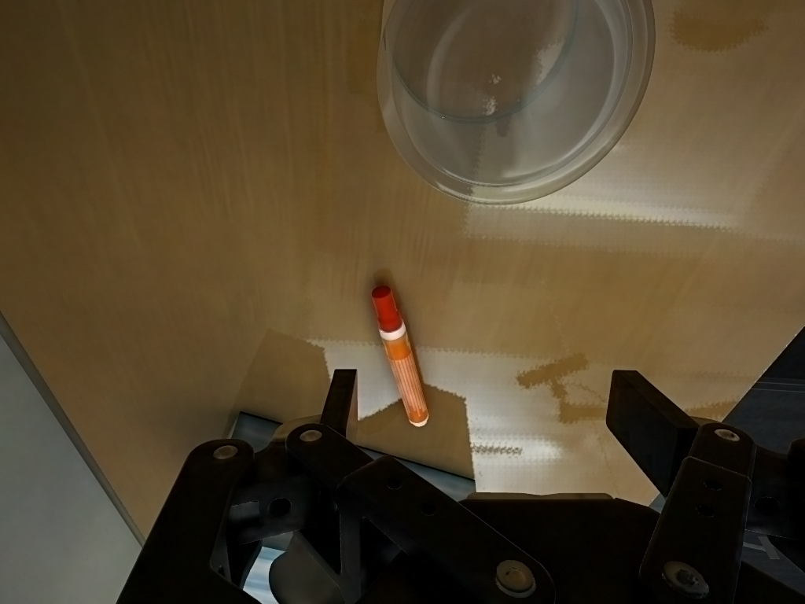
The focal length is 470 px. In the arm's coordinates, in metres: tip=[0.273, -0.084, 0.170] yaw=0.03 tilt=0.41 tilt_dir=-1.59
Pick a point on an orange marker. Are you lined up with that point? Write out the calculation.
Orange marker: pixel (417, 402)
Going straight down, the gripper lands at: (453, 217)
Offset right in the image ≈ -0.014 m
Offset up in the image ≈ -0.144 m
Image right, in the arm's axes = (cos(yaw), sin(yaw)) = (cos(0.03), sin(0.03)) = (1.000, 0.030)
Image up, in the arm's axes = (-sin(yaw), cos(yaw)) = (-0.030, 1.000)
Move = offset right × image right + offset up × image up = -0.014 × (1.000, 0.030) + (-0.144) × (-0.030, 1.000) = (-0.010, -0.144) m
Target = tip + move = (0.273, -0.084) + (-0.010, -0.144) = (0.263, -0.228) m
Distance to move = √((-0.010)² + (-0.144)²) = 0.144 m
Lined up (within 0.02 m)? 0.144 ≥ 0.02, so no
